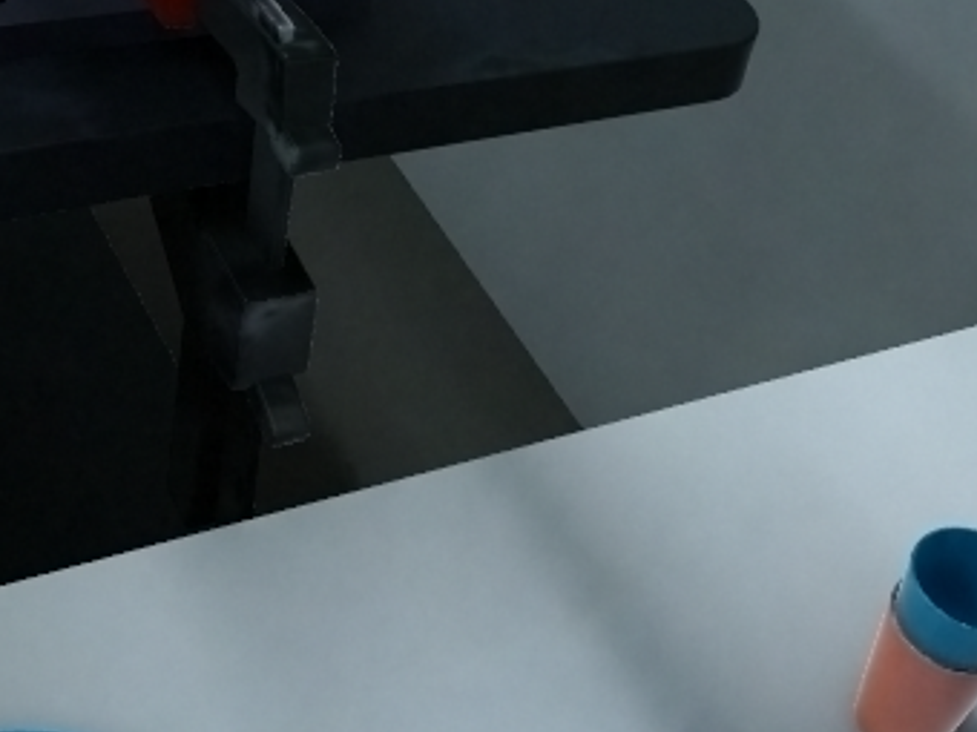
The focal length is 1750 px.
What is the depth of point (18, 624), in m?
0.504
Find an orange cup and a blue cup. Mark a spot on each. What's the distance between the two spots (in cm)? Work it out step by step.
Orange cup: pixel (915, 687), depth ≈ 52.2 cm
Blue cup: pixel (943, 595), depth ≈ 54.5 cm
Offset in the image plane ≈ 2.7 cm
Depth offset = 54.5 − 52.2 = 2.3 cm
Straight-line distance = √(offset in the image plane² + depth offset²) = √(2.7² + 2.3²) = 3.5 cm
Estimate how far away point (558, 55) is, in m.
0.587
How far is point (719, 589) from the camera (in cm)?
58.4
